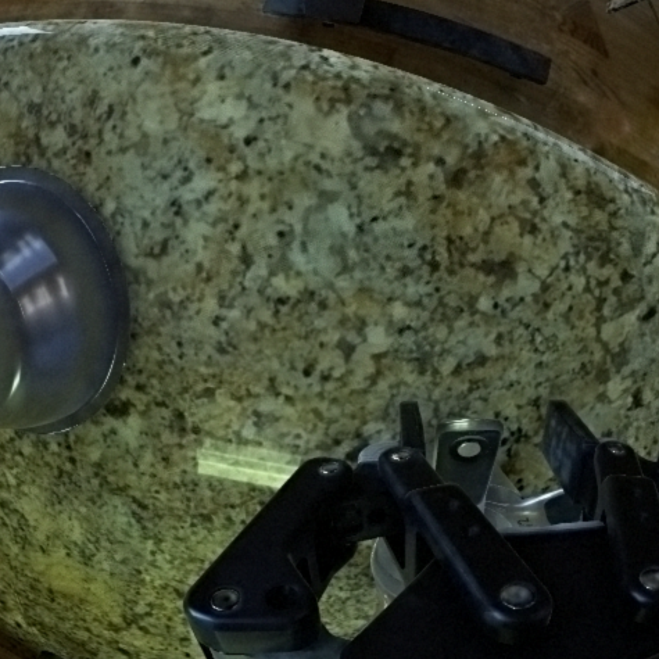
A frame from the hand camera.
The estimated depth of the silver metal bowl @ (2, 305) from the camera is 5.8 inches.
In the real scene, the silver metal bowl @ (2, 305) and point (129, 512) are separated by 5.8 inches, point to point.
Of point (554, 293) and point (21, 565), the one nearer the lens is point (554, 293).
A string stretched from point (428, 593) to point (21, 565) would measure 13.1 inches.
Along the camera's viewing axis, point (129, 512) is 9.4 inches out.
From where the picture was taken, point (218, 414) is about 8.7 inches away.
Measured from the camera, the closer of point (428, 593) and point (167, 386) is point (428, 593).
